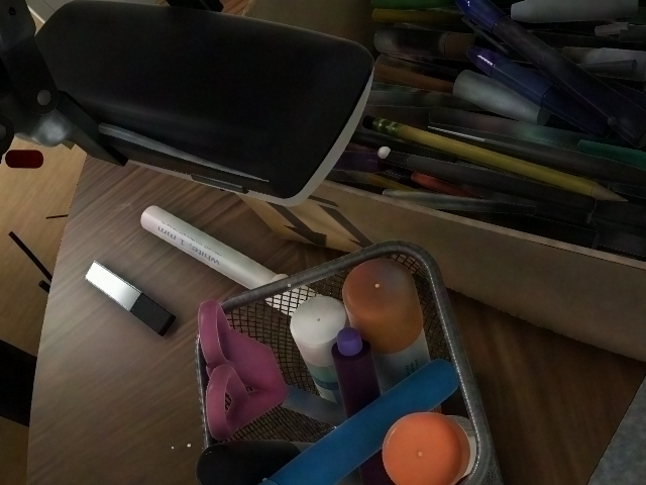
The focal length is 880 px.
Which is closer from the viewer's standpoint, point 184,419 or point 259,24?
point 259,24

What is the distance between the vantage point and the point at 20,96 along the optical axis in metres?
0.282

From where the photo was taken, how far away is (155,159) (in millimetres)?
302

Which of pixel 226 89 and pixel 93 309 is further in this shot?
pixel 93 309

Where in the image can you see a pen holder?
(463,394)

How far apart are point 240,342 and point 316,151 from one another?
90 mm

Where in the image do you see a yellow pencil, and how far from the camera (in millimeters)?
(559, 178), 371 millimeters

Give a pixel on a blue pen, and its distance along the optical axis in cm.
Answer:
(563, 68), 39.2 cm

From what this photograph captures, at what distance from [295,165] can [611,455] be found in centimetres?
63.5

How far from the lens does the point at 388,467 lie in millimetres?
290

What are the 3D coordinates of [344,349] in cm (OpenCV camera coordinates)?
(0.8, 3.8, 31.9)

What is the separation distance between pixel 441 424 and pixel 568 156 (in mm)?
141

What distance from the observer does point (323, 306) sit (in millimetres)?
337

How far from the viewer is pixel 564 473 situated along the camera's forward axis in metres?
0.371

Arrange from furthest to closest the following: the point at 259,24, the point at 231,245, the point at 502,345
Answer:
1. the point at 231,245
2. the point at 502,345
3. the point at 259,24

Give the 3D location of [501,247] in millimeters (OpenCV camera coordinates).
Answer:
(66, 2, 326)

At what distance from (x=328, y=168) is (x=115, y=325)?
0.253 m

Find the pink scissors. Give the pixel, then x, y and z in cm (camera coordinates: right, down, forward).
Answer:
(226, 349), at (-3.5, 3.9, 32.2)

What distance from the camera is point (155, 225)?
1.639 ft

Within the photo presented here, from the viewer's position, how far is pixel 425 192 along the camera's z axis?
15.67 inches

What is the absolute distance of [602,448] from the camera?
36.9 centimetres
